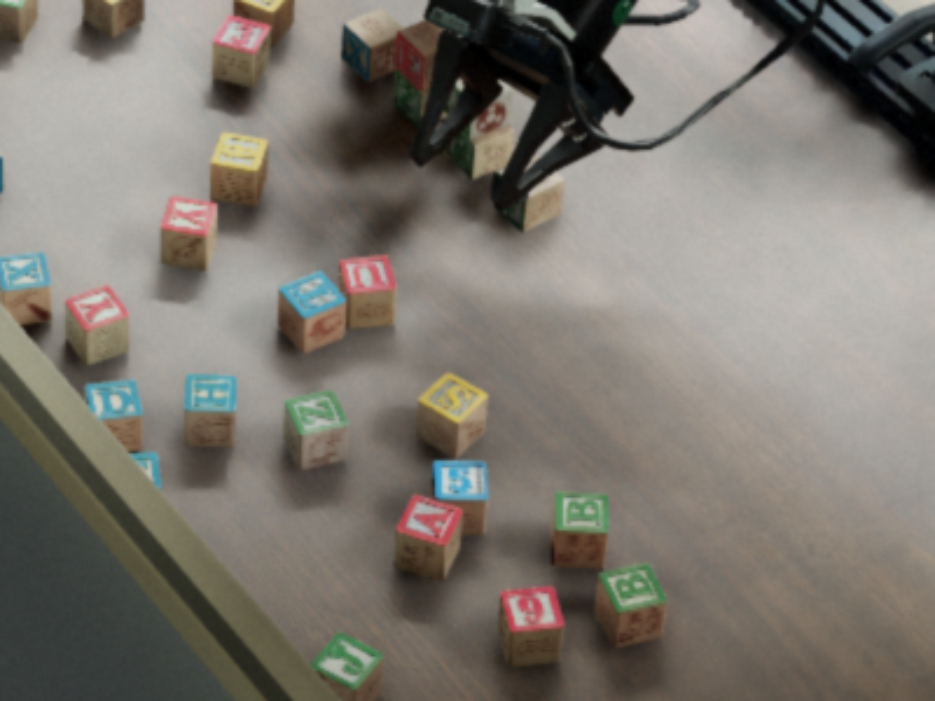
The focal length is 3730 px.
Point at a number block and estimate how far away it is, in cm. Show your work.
Location: (536, 634)
Endpoints: (526, 589), (534, 663)
Span in pixels = sqrt((534 - 526)**2 + (663 - 589)**2) = 74 px
Real span ~ 4.0 cm
Depth = focal length * real span / span in pixels = 3730 * 4.0 / 74 = 201.6 cm
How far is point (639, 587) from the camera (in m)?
2.035
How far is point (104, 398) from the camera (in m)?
2.138
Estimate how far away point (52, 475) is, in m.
1.643
